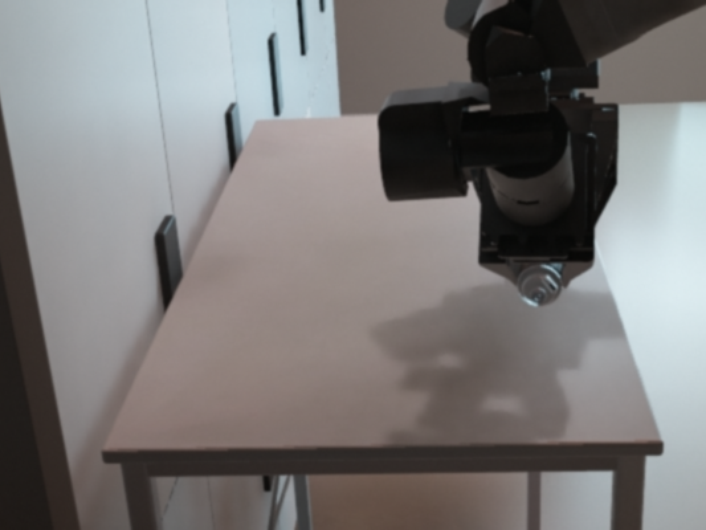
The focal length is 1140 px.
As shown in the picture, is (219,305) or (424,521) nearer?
(219,305)

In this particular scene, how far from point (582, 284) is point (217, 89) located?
0.558 metres

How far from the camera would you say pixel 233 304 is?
3.305 feet

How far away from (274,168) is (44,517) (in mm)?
600

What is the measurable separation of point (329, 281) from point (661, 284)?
6.126 ft

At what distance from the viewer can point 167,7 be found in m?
1.125

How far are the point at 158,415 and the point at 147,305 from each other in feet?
0.658

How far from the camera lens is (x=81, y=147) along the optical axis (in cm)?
84.9

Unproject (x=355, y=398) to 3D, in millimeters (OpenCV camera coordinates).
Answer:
(2, 99, 848)

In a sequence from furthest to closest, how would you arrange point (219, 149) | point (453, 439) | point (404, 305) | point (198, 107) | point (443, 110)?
point (219, 149) > point (198, 107) > point (404, 305) > point (453, 439) > point (443, 110)

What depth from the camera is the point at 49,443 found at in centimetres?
79.7

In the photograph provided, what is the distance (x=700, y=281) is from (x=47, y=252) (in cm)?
223.1

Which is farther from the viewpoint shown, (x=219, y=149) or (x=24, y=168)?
(x=219, y=149)

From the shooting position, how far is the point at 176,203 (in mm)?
1143

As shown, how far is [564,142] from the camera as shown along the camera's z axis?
720 millimetres

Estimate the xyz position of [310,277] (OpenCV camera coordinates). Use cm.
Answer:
(-3.9, 1.2, 104.9)

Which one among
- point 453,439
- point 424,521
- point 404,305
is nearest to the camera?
point 453,439

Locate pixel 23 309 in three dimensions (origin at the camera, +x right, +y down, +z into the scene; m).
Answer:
(-0.217, 0.029, 0.755)

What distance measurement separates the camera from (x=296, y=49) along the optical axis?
2.093 meters

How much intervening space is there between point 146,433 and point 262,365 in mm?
121

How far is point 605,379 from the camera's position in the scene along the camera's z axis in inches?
33.55

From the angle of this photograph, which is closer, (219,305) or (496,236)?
(496,236)

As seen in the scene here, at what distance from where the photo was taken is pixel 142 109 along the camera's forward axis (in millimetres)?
1022
